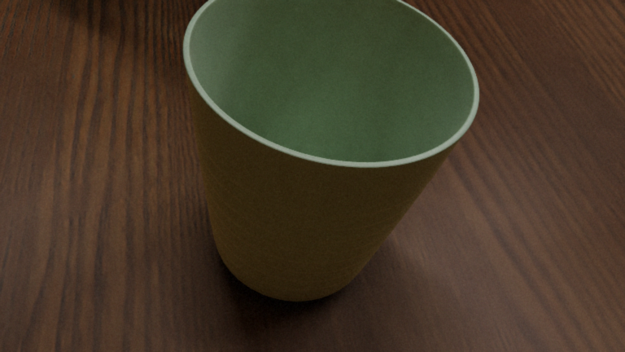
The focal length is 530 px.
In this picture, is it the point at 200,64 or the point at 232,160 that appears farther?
the point at 200,64

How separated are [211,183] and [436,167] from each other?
0.06 metres

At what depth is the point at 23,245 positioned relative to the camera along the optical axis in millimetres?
179

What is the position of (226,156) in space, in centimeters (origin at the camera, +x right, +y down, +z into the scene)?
(-2.0, -0.4, 12.4)

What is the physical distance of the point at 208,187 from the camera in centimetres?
14.9

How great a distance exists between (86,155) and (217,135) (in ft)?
0.36

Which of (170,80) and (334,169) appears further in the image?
(170,80)

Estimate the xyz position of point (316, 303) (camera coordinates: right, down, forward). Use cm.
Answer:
(0.1, 4.4, 18.4)

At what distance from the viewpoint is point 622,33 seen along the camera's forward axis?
0.35 meters

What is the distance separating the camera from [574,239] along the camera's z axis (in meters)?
0.22

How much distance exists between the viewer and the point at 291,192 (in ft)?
0.40

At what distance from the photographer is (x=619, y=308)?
20.4 centimetres

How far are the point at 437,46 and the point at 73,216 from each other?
0.14m

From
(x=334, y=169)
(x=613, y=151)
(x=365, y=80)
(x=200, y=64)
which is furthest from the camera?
(x=613, y=151)

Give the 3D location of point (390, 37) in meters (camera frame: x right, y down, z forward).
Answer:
(0.024, -0.043, 0.165)

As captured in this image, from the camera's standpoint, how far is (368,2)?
162 millimetres

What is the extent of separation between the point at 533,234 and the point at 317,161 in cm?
14.5

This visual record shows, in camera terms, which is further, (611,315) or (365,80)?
(611,315)

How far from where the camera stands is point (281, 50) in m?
0.17

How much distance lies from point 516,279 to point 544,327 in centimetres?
2.0

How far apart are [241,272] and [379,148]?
6.3 cm

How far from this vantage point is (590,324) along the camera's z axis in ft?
0.65

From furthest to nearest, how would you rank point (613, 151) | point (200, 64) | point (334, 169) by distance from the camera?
point (613, 151), point (200, 64), point (334, 169)
